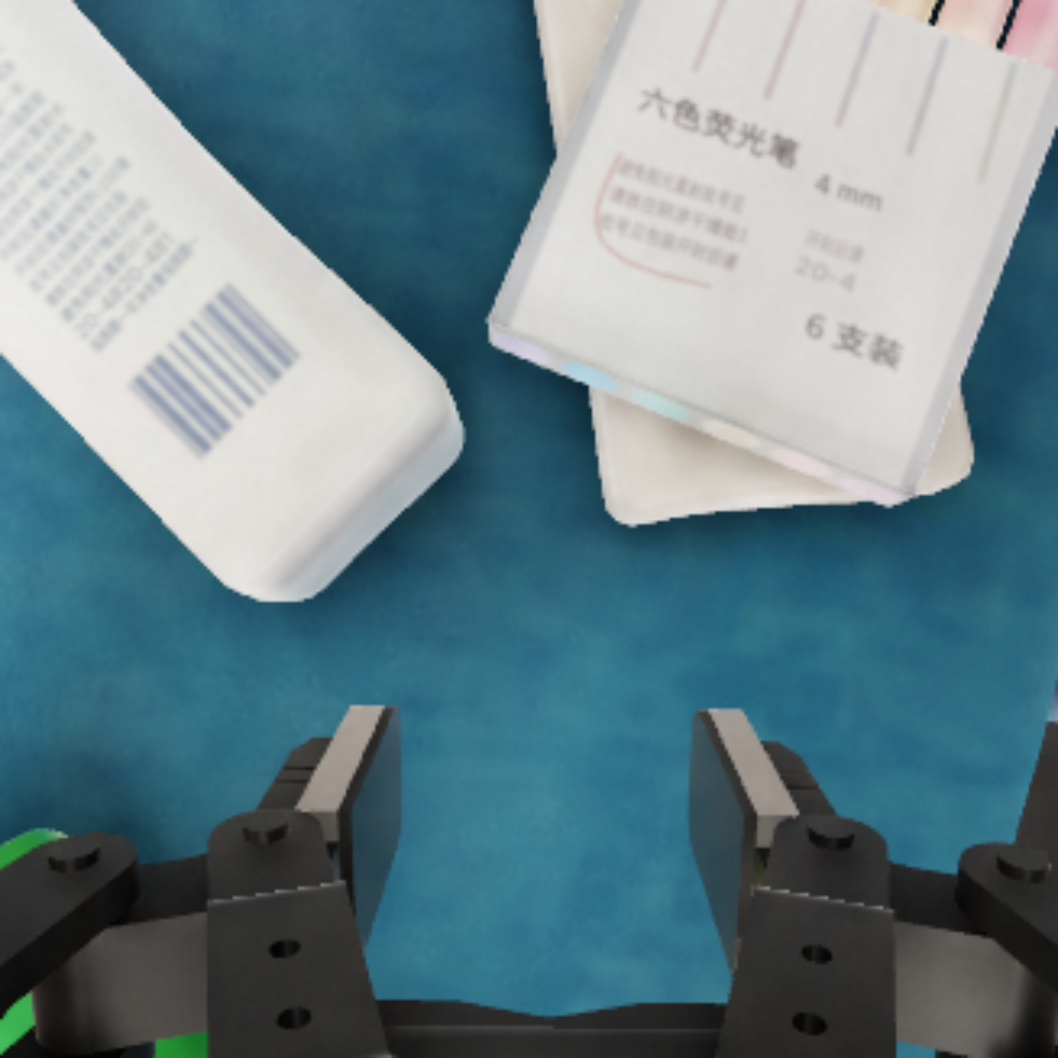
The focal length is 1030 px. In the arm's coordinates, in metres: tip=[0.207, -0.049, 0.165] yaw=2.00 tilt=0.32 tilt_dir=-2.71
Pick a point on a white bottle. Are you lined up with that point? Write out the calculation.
White bottle: pixel (296, 418)
Where the gripper would land: (542, 734)
Gap right in the image ≈ -0.050 m
Gap up in the image ≈ 0.065 m
Image right, in the arm's axes = (cos(yaw), sin(yaw)) = (cos(2.00), sin(2.00)) = (-0.416, 0.909)
Image up, in the arm's axes = (-sin(yaw), cos(yaw)) = (-0.909, -0.416)
Move = gap right * image right + gap up * image up = -0.050 * (-0.416, 0.909) + 0.065 * (-0.909, -0.416) = (-0.038, -0.072) m
New position = tip + move = (0.207, -0.049) + (-0.038, -0.072) = (0.169, -0.121) m
Length of the move = sqrt((-0.038)^2 + (-0.072)^2) = 0.081 m
Lined up (within 0.02 m)? 0.081 >= 0.02, so no
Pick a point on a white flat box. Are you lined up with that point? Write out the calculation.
White flat box: pixel (648, 461)
Where the gripper would land: (542, 734)
Gap right in the image ≈ 0.023 m
Gap up in the image ≈ 0.061 m
Image right, in the arm's axes = (cos(yaw), sin(yaw)) = (cos(2.00), sin(2.00)) = (-0.416, 0.909)
Image up, in the arm's axes = (-sin(yaw), cos(yaw)) = (-0.909, -0.416)
Move = gap right * image right + gap up * image up = 0.023 * (-0.416, 0.909) + 0.061 * (-0.909, -0.416) = (-0.065, -0.004) m
New position = tip + move = (0.207, -0.049) + (-0.065, -0.004) = (0.142, -0.053) m
Length of the move = sqrt((-0.065)^2 + (-0.004)^2) = 0.065 m
Lined up (within 0.02 m)? 0.065 >= 0.02, so no
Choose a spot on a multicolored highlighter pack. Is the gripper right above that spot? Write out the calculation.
Multicolored highlighter pack: pixel (888, 195)
Where the gripper would land: (542, 734)
Gap right in the image ≈ 0.069 m
Gap up in the image ≈ 0.115 m
Image right, in the arm's axes = (cos(yaw), sin(yaw)) = (cos(2.00), sin(2.00)) = (-0.416, 0.909)
Image up, in the arm's axes = (-sin(yaw), cos(yaw)) = (-0.909, -0.416)
Move = gap right * image right + gap up * image up = 0.069 * (-0.416, 0.909) + 0.115 * (-0.909, -0.416) = (-0.133, 0.015) m
New position = tip + move = (0.207, -0.049) + (-0.133, 0.015) = (0.074, -0.034) m
Length of the move = sqrt((-0.133)^2 + 0.015^2) = 0.134 m
Lined up (within 0.02 m)? 0.134 >= 0.02, so no
